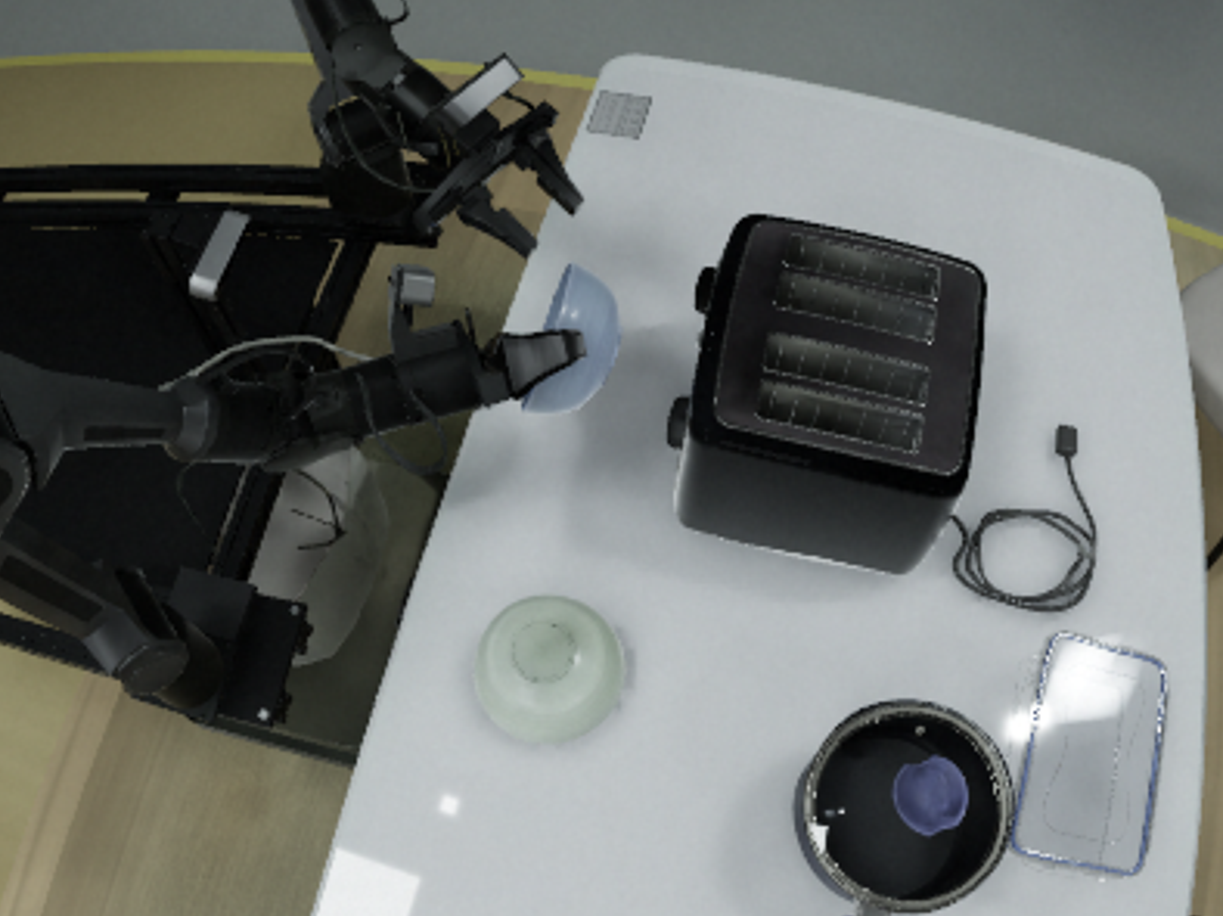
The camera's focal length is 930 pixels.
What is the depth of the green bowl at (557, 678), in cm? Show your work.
True size ≈ 12.5 cm
Edges: (495, 723), (601, 616)
Size in the image = sqrt((601 - 495)^2 + (723 - 616)^2) = 151 px
Depth = focal length * true size / size in the image = 930 * 12.5 / 151 = 77.0 cm
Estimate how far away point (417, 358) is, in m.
0.65
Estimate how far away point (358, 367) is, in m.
0.65
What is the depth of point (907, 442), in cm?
72.7
